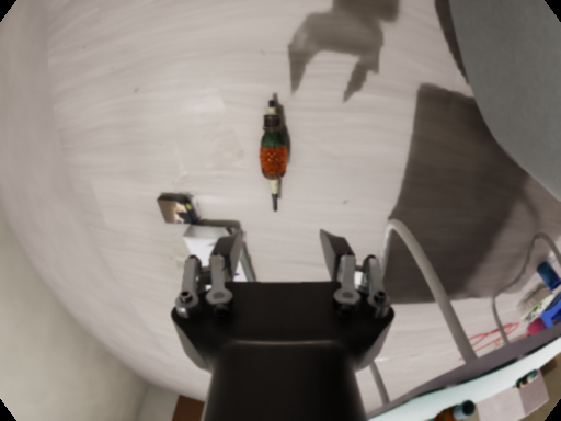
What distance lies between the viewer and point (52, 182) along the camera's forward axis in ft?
1.354

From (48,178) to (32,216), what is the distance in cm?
33.2

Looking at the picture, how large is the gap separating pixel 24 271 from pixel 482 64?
70.50 inches

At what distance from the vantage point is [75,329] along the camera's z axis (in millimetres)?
1034

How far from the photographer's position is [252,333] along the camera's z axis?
0.075m

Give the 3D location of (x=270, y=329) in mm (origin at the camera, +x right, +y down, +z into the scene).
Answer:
(-4, 43, 77)

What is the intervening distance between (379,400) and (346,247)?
1941 mm

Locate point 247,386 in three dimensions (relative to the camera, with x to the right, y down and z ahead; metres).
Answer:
(-0.008, 0.042, 0.045)

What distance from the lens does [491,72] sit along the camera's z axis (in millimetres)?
125

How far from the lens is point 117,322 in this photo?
2.707 ft

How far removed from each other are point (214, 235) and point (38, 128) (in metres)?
0.551

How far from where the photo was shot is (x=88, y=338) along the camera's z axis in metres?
1.147

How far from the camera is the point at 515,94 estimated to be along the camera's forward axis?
10.6cm

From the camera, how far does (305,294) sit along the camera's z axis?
0.098 meters

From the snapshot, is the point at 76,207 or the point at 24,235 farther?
the point at 24,235

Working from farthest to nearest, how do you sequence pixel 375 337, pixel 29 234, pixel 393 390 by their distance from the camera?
pixel 393 390 → pixel 29 234 → pixel 375 337

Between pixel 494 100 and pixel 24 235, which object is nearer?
pixel 494 100

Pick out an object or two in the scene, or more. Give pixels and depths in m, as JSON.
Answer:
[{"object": "black box", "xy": [180, 212], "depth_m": 0.393}, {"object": "copper-wrapped spindle", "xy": [276, 157], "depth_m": 0.302}]
